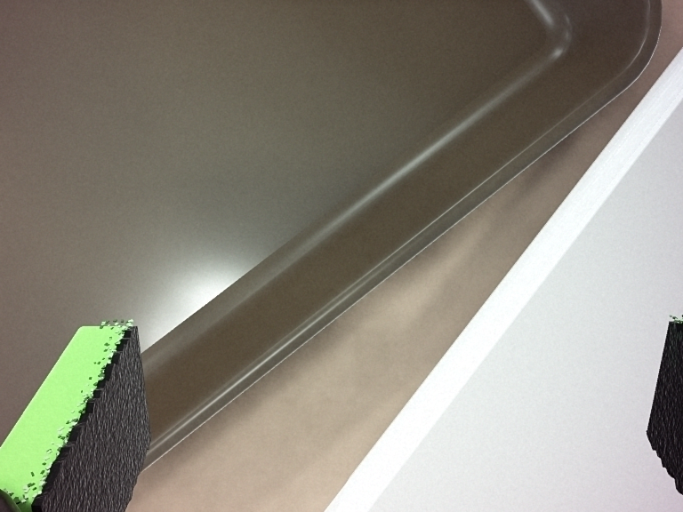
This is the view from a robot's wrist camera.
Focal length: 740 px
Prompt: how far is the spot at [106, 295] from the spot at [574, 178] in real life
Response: ~6.3in

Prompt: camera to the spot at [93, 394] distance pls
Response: ~4.0in

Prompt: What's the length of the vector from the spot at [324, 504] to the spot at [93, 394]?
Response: ~5.9in

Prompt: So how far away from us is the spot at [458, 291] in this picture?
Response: ~9.7in

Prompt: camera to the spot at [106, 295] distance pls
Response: ~9.0in

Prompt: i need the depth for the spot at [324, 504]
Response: ~9.3in

